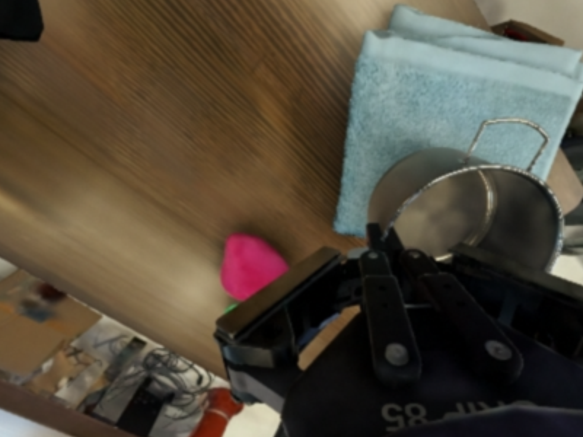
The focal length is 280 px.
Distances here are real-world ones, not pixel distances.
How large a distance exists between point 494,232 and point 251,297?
17.8 centimetres

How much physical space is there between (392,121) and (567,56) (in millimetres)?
130

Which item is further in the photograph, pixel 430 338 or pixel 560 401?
pixel 430 338

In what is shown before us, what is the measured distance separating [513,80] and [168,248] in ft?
1.064

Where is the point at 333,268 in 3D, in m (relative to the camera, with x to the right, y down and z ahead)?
(0.019, 0.021, 0.113)

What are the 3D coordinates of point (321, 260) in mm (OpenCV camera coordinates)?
(15, 18, 113)

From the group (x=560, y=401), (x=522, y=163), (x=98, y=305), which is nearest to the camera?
(x=560, y=401)

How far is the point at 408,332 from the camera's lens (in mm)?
72

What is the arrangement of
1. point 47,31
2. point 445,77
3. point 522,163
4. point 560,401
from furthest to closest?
point 47,31 > point 522,163 > point 445,77 > point 560,401

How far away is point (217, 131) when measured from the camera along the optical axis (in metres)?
0.253

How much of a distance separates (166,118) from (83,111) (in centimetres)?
6.4

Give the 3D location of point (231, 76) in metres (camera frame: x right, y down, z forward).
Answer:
(-0.039, -0.106, 0.235)

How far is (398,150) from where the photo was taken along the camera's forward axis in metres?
0.209

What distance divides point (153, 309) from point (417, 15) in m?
0.363

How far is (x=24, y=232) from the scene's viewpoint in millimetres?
315

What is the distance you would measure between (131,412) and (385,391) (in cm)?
166.3

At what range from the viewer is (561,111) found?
189 mm

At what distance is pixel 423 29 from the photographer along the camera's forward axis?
0.184 meters

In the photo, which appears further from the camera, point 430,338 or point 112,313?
point 112,313

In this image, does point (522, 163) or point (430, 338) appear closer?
point (430, 338)

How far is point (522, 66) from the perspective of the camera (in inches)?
7.04

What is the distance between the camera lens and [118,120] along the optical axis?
26.0 cm

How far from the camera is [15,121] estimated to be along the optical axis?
272mm
